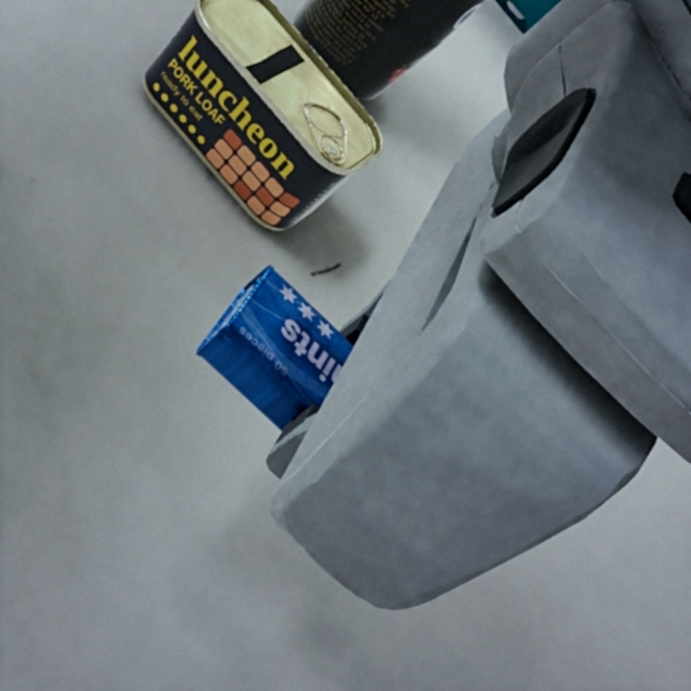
| the blue packet seen at column 283, row 328 camera depth | 349 mm |
| the tin seen at column 262, row 137 camera depth | 502 mm |
| the point at column 360, row 547 camera depth | 247 mm |
| the point at column 640, row 46 camera depth | 235 mm |
| the point at column 622, row 451 camera depth | 232 mm |
| the point at column 81, row 651 camera depth | 362 mm |
